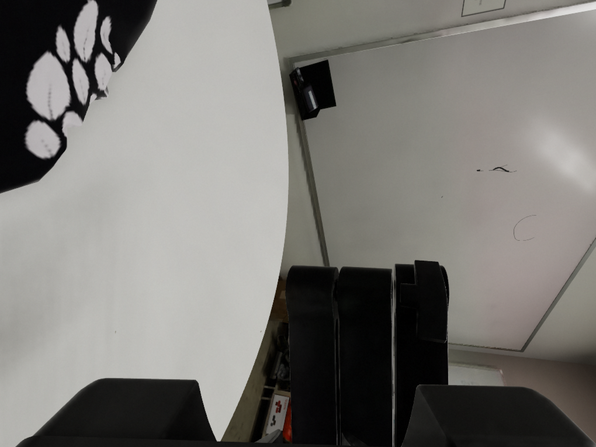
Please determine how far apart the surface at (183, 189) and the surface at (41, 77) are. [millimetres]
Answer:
about 180mm
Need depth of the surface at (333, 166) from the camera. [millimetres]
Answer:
about 1521mm
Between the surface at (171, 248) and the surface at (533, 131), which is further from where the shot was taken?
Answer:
the surface at (533, 131)
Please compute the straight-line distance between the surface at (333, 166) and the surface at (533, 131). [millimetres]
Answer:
about 899mm
